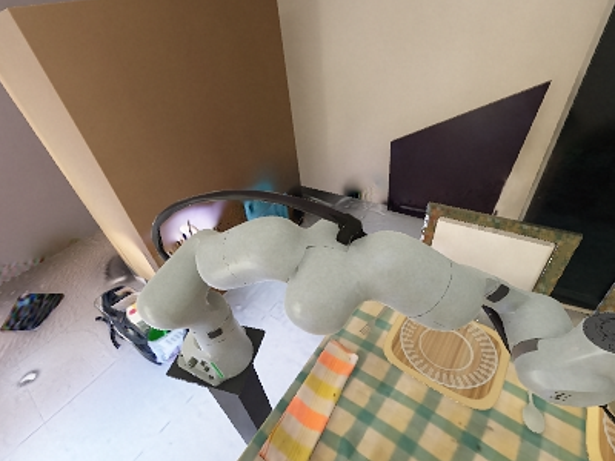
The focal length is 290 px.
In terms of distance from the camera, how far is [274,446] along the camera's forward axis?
2.100 feet

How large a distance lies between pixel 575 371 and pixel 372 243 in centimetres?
34.4

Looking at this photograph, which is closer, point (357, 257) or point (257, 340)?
point (357, 257)

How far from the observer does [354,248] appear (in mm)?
459

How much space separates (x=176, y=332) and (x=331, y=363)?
114.2 cm

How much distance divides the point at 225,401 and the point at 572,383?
890 millimetres

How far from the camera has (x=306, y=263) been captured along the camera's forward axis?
0.441 m

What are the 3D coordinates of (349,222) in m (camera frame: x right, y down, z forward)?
(0.062, -0.011, 0.459)

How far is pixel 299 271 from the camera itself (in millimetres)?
437

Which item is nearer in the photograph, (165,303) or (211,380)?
(165,303)

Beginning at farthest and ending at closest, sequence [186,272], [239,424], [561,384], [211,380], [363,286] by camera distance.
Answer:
1. [239,424]
2. [211,380]
3. [186,272]
4. [561,384]
5. [363,286]

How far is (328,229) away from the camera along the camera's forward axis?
49.3 cm

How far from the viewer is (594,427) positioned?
0.645 metres

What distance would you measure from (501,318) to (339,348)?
40.9 cm

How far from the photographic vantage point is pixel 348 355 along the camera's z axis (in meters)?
0.802

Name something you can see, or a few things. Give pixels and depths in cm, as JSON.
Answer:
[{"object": "striped orange yellow towel", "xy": [306, 426], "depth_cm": 66.9}]

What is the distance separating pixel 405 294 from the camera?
40.5 cm

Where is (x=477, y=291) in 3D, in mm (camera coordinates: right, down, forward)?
(236, 88, 428)
